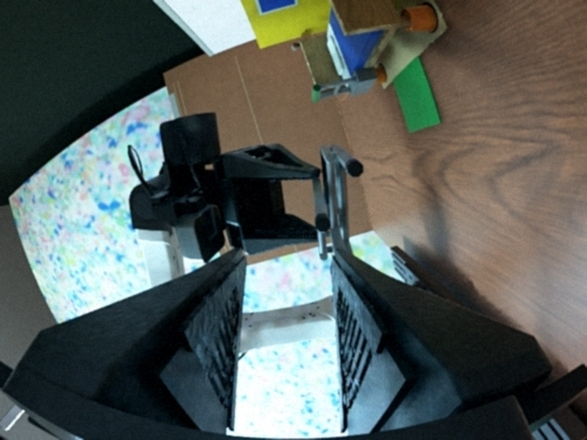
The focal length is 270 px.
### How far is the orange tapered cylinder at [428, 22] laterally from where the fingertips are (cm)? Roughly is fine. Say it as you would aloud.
Fourteen centimetres right

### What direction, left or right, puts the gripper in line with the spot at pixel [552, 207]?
Right

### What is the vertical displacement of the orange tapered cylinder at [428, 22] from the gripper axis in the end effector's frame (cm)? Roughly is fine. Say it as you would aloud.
Fifteen centimetres up

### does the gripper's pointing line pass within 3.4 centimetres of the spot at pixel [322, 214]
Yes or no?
Yes

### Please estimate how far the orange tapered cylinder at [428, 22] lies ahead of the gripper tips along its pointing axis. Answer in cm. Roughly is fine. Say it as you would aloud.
Eighteen centimetres

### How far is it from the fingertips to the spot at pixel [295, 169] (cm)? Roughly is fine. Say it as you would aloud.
Thirteen centimetres

